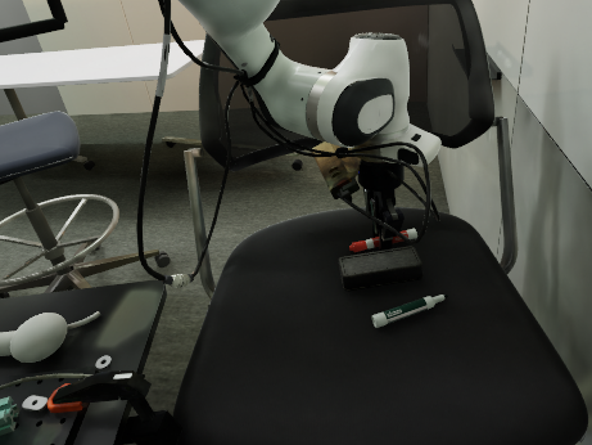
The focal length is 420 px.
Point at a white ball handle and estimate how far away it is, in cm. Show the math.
Location: (21, 344)
Endpoints: (27, 320), (40, 359)
Span in the image = √((40 − 27)² + (359 − 320)²) = 41 px
True span ≈ 5.2 cm
Distance from the camera = focal length × true span ÷ span in the image = 420 × 5.2 ÷ 41 = 53.3 cm
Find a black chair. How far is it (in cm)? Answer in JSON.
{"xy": [265, 404], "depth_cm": 51.5}
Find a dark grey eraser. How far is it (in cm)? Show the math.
Location: (353, 279)
Endpoints: (340, 274), (422, 261)
Span in the image = √((422 − 340)² + (274 − 261)²) = 83 px
True span ≈ 12.9 cm
Distance from the camera = focal length × true span ÷ span in the image = 420 × 12.9 ÷ 83 = 65.3 cm
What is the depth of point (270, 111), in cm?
59.8
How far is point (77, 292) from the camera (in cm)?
62.5
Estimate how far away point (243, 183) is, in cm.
253.7
